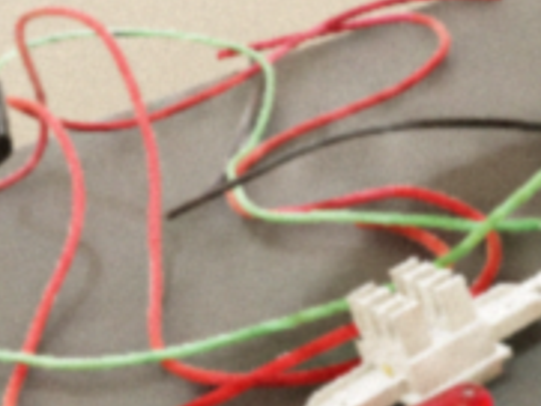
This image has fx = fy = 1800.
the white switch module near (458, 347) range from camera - 53 centimetres
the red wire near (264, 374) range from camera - 55 centimetres
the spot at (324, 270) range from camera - 65 centimetres
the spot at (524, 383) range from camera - 53 centimetres
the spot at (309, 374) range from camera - 56 centimetres
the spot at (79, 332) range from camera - 67 centimetres
